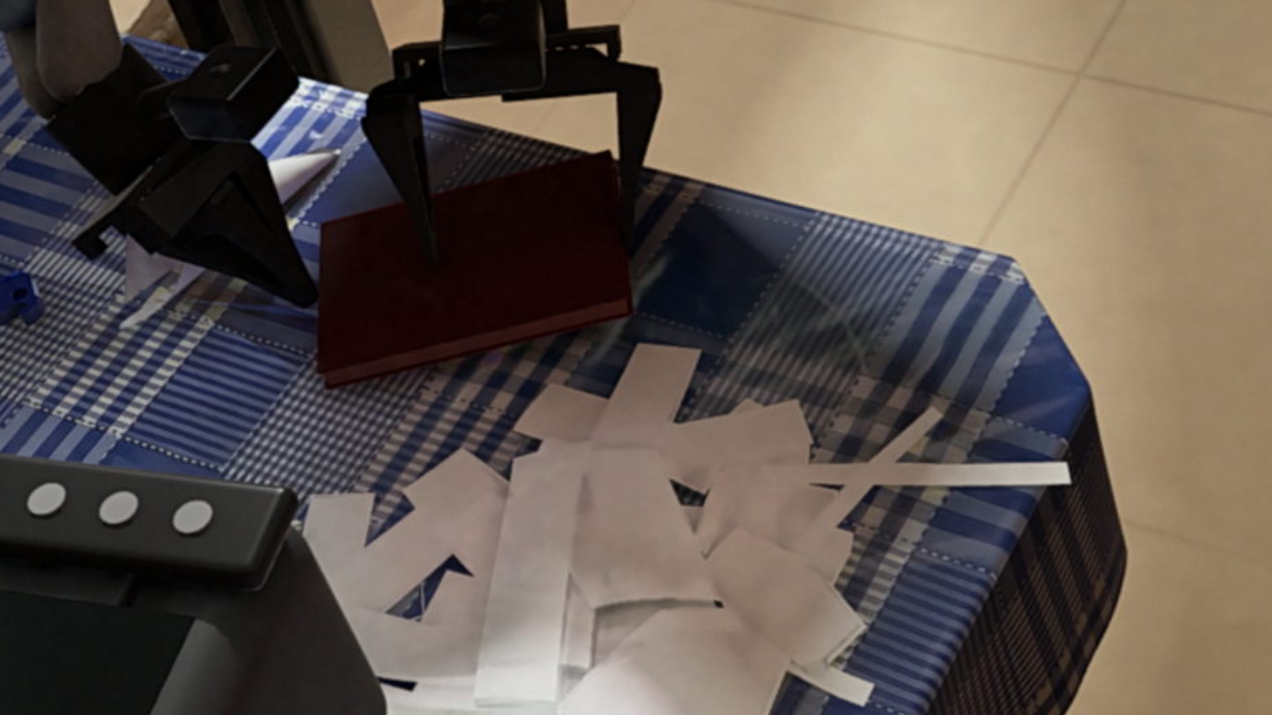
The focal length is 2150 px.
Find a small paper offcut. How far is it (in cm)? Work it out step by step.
Pixel: (797, 608)
Edge pixels: (716, 547), (847, 645)
Apparent size = √((847 − 716)² + (645 − 547)²) = 164 px
True size ≈ 7.0 cm
Distance from the camera = focal length × true size / apparent size = 2150 × 7.0 / 164 = 91.8 cm
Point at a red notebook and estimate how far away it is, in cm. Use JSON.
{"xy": [549, 273], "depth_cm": 100.2}
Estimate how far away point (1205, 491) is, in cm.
178.3
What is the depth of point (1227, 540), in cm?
174.8
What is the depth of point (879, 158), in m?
2.106
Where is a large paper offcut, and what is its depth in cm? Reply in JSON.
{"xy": [545, 473], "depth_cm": 94.3}
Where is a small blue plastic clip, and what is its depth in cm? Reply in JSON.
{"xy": [11, 296], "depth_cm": 108.7}
